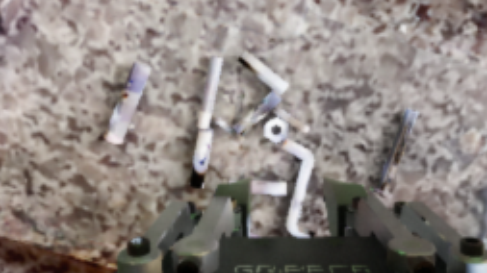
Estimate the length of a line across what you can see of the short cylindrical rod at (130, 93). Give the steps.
Real size ≈ 4.5 cm
Endpoints: (111, 141), (143, 63)
Apparent size = √((143 - 111)² + (141 - 63)²) = 84 px
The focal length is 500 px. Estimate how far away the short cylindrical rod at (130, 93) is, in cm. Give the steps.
Distance from the camera = focal length · real size / apparent size = 500 · 4.5 / 84 = 26.8 cm
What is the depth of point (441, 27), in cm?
26.8
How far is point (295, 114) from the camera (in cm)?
27.5
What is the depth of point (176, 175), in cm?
28.0
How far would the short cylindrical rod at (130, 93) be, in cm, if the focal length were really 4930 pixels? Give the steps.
Distance from the camera = focal length · real size / apparent size = 4930 · 4.5 / 84 = 264.1 cm
